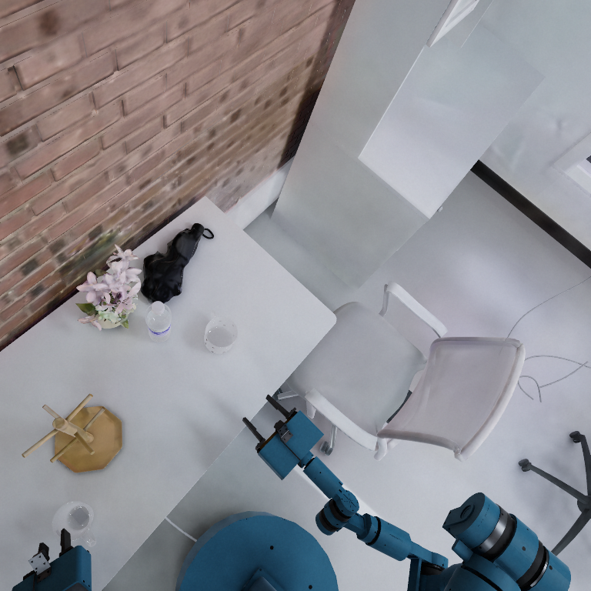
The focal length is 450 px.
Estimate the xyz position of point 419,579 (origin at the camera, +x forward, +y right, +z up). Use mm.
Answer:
(1054, 292, -672)

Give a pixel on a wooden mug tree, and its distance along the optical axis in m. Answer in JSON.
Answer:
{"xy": [95, 430], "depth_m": 1.143}

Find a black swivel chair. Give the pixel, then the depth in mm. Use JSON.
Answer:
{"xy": [583, 501], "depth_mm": 2096}

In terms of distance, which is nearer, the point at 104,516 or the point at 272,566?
the point at 104,516

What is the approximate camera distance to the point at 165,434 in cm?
118.9

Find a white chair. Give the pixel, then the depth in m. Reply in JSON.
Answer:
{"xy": [460, 418], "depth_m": 1.338}

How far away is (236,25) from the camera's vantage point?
1025 mm

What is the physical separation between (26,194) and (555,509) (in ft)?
8.39

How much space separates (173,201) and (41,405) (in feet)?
2.28

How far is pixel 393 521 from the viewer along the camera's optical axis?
197.5 cm

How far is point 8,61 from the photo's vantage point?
643 millimetres

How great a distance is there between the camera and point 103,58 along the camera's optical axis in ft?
2.55

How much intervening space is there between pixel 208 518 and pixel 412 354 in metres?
1.05

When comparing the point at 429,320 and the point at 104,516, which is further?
the point at 429,320

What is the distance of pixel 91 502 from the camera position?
1.09 m

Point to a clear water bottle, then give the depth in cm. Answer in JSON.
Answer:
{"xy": [155, 328], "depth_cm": 113.4}

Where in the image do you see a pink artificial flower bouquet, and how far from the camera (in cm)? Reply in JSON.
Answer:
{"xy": [103, 288], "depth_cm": 112.8}

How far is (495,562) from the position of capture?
0.75 metres

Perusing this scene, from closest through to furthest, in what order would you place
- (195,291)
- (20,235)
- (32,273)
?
1. (20,235)
2. (32,273)
3. (195,291)

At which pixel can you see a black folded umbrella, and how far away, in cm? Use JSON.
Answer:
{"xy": [158, 272], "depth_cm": 127.6}

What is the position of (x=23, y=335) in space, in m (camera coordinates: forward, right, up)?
(1.191, -0.728, -0.106)

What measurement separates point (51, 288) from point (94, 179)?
0.36 meters

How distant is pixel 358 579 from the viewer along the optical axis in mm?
1853
